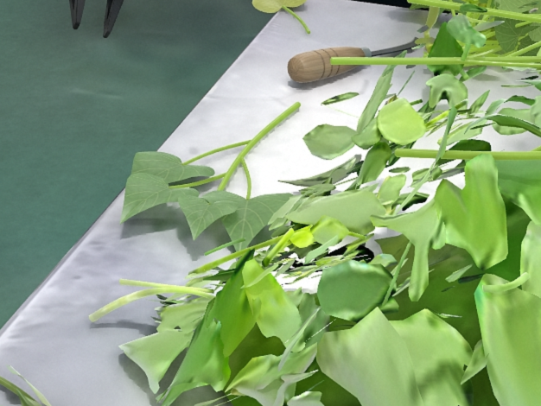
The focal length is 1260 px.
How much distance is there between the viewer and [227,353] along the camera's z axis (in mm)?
699

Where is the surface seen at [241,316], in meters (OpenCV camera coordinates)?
(-0.016, 0.064, 0.708)

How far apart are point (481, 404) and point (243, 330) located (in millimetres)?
137

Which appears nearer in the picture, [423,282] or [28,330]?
[423,282]

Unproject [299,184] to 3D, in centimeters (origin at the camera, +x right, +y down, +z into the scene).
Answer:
(2.2, -1.4, 96.3)

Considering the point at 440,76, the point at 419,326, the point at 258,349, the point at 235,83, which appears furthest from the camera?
the point at 235,83

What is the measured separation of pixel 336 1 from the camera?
53.68 inches

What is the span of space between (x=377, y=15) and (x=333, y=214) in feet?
2.002

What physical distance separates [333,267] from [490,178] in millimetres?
104

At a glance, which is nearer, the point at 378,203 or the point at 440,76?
the point at 378,203

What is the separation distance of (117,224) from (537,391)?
0.371 m

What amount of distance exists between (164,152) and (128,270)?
0.549 ft

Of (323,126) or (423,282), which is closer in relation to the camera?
(423,282)

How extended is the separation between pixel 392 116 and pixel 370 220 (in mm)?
90

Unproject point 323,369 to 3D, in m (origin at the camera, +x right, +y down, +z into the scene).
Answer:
(0.028, 0.088, 0.666)

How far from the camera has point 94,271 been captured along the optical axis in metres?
0.852

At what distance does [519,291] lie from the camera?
26.74 inches

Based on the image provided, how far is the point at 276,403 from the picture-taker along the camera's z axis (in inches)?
26.06

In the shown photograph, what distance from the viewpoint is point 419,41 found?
3.514 ft

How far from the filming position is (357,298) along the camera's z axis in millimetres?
692

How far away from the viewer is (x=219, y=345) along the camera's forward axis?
0.717 meters

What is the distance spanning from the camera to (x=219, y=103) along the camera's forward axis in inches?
43.66

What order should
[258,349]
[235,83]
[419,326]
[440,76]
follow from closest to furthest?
[419,326], [258,349], [440,76], [235,83]
